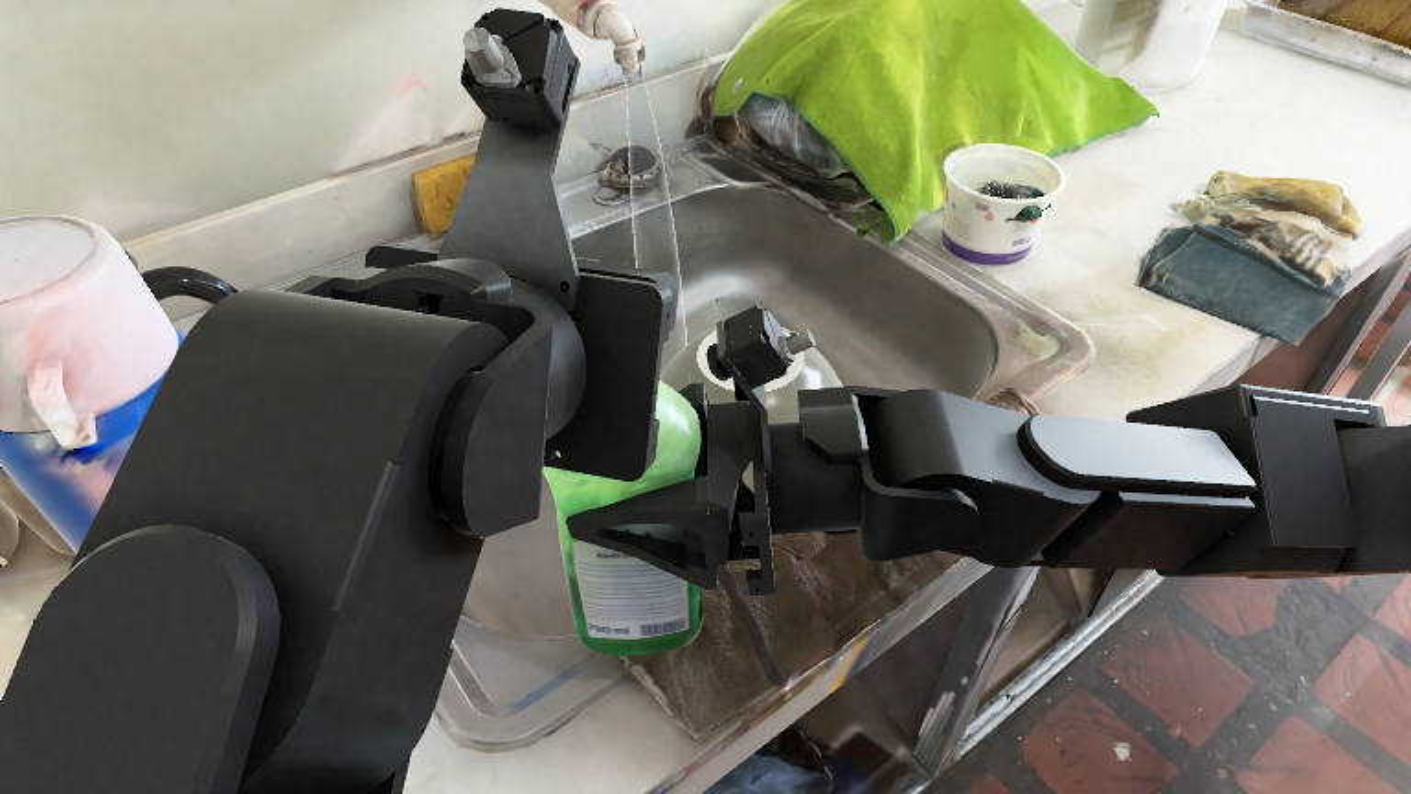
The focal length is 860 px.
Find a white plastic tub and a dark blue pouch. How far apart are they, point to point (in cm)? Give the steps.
White plastic tub: at (969, 215), depth ≈ 84.4 cm
Dark blue pouch: at (1285, 306), depth ≈ 82.2 cm
Offset in the image plane ≈ 30.8 cm
Depth offset = 84.4 − 82.2 = 2.2 cm
Total distance = √(offset in the image plane² + depth offset²) = √(30.8² + 2.2²) = 30.9 cm
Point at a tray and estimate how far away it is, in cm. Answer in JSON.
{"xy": [1264, 22], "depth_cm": 127.8}
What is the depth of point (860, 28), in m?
0.90
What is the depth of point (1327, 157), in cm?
103.6
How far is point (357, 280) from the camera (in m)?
0.23
